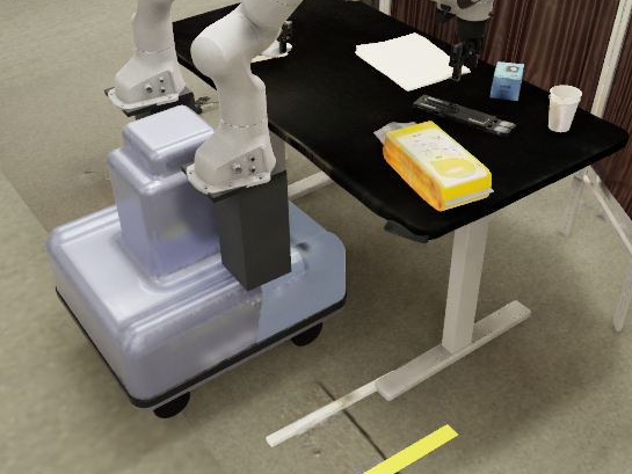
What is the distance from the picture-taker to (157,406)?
2135 mm

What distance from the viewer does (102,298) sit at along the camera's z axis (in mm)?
2118

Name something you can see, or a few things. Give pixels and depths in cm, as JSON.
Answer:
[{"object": "yellow tissue pack", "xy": [430, 166], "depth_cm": 180.6}, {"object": "white paper cup", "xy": [561, 117], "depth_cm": 202.8}, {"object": "folded laptop stand", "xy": [434, 106], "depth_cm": 216.2}, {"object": "blue box", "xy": [505, 80], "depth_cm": 216.2}]

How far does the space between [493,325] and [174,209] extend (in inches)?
43.35

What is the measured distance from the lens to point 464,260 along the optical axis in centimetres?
220.3

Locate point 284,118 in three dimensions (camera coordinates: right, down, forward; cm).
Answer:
(-8.5, -32.1, 214.8)

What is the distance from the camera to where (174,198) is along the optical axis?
2.042 meters

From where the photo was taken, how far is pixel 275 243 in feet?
6.772

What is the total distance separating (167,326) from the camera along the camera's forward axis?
2.029 meters

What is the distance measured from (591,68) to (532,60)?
0.206 meters

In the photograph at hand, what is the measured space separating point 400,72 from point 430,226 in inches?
28.78

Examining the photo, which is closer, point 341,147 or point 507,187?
point 507,187

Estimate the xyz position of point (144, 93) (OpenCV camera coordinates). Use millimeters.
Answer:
(-481, -403, 2199)

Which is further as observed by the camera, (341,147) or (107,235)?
(107,235)

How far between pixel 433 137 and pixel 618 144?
1.606 ft

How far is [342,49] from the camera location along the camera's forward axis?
247.8 cm

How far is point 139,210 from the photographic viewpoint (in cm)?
204.6

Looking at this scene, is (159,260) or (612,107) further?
(612,107)
